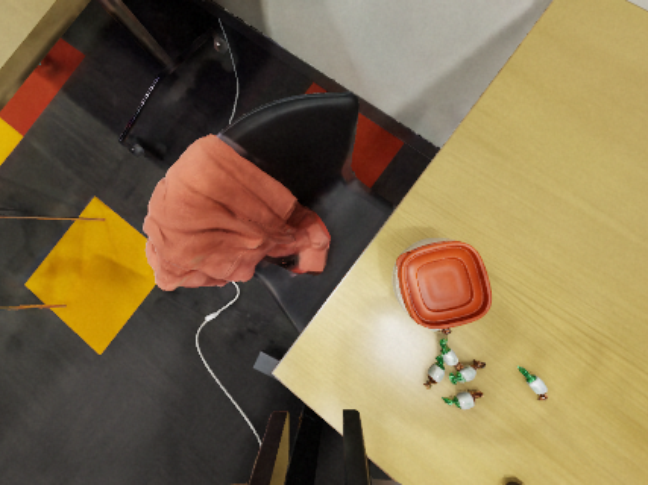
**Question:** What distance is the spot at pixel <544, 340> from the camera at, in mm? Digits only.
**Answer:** 357

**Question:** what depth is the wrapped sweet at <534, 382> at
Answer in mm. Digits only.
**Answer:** 339

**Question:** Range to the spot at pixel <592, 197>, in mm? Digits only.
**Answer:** 366

